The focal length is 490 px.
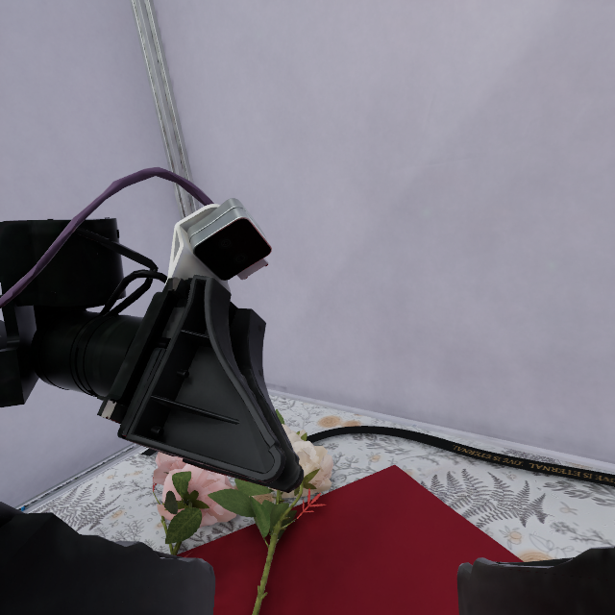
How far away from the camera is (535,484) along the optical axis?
0.56 meters

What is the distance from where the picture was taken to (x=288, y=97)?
744 millimetres

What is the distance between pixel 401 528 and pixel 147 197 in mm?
714

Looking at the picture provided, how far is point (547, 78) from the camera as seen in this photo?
517 mm

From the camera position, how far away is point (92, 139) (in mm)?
835

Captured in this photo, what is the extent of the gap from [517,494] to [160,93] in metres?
0.85

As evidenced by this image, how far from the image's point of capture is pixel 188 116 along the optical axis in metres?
0.91

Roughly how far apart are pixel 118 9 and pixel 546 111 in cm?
74.1

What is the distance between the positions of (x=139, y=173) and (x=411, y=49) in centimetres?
43.2

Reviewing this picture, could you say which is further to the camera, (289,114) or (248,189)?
(248,189)

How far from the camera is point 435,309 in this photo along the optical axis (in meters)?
0.69

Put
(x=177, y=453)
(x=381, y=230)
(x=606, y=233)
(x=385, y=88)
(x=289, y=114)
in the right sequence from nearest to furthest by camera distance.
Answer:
(x=177, y=453), (x=606, y=233), (x=385, y=88), (x=381, y=230), (x=289, y=114)

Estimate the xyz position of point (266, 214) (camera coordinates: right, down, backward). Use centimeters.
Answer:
(-7.1, -16.1, -85.0)

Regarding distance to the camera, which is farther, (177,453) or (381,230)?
(381,230)

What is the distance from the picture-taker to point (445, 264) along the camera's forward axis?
0.66 m

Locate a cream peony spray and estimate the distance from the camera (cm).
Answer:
[317, 459], 60.7 cm

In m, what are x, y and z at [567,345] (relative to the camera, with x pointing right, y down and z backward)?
(0.311, 0.045, -0.586)

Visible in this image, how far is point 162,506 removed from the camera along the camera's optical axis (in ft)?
1.95
